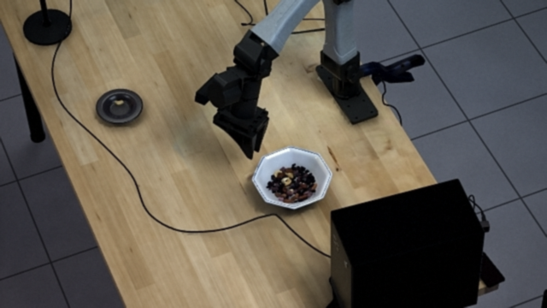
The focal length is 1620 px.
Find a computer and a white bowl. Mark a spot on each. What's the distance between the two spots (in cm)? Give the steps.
Computer: at (367, 253), depth ≈ 317.4 cm
White bowl: at (263, 171), depth ≈ 359.8 cm
Gap in the image plane ≈ 25.8 cm
Depth gap = 359.8 - 317.4 = 42.4 cm
Total distance = √(gap in the image plane² + depth gap²) = √(25.8² + 42.4²) = 49.6 cm
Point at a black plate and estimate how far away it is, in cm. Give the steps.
Position in the image: (124, 109)
Opposite edges: (95, 106), (142, 106)
Size in pixels = 142 - 95 = 47 px
Physical size ≈ 11.0 cm
Depth = focal length · physical size / size in pixels = 1620 · 11.0 / 47 = 379.1 cm
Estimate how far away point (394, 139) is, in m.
3.699
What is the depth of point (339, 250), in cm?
324.3
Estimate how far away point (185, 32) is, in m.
3.946
